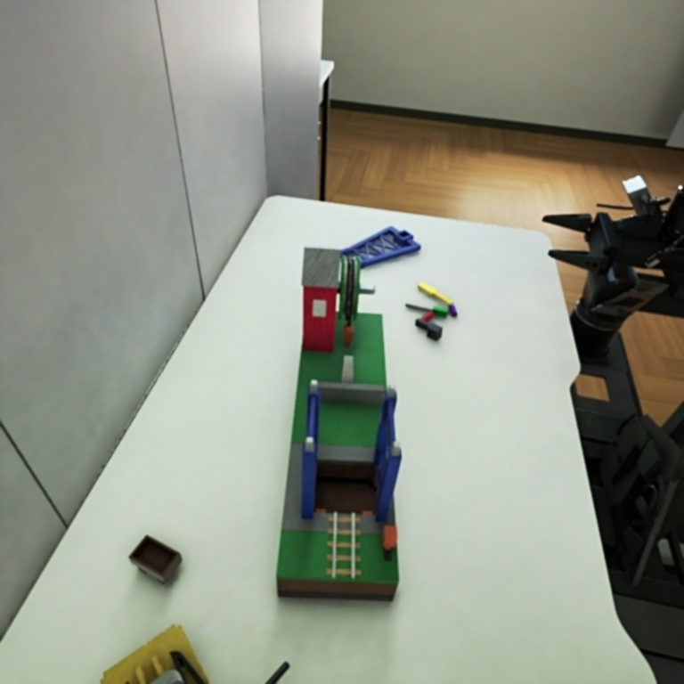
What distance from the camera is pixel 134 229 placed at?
1.944 feet

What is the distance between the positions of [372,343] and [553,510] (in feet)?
0.99

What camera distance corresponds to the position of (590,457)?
0.76 m

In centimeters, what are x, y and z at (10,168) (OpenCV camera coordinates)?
(-25.7, -13.4, 39.8)

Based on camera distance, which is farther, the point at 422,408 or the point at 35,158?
the point at 422,408

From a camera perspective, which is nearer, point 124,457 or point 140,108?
point 140,108

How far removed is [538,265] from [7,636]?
938 mm

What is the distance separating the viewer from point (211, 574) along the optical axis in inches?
20.47

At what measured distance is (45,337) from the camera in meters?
0.47

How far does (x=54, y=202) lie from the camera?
0.45m

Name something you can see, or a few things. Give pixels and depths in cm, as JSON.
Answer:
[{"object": "backstay", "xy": [403, 239], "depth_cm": 97.6}, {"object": "tub", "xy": [150, 549], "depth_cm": 51.7}]

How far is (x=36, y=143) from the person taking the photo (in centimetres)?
42.2

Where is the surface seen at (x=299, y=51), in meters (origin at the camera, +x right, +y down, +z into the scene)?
(-0.094, -0.649, 1.145)

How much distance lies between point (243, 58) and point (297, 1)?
0.32 m

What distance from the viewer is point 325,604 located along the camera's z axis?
19.89 inches

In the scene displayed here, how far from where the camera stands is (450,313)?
33.09 inches

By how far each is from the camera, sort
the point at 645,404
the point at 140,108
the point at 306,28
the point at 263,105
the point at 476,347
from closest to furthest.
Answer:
the point at 140,108, the point at 476,347, the point at 263,105, the point at 306,28, the point at 645,404

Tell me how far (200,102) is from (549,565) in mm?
727
